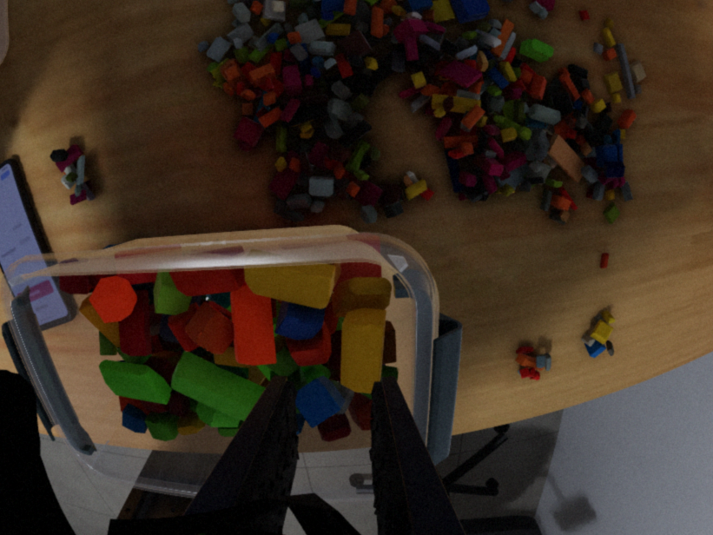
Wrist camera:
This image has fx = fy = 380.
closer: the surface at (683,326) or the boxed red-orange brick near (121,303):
boxed red-orange brick near (121,303)
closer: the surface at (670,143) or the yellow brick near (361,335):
yellow brick near (361,335)
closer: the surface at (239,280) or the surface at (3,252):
surface at (239,280)
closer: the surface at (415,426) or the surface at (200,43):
surface at (415,426)
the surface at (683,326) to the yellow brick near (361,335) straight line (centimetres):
41.3
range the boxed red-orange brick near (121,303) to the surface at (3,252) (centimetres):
23.9
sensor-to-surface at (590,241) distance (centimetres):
29.1
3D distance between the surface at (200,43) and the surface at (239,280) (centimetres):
18.0
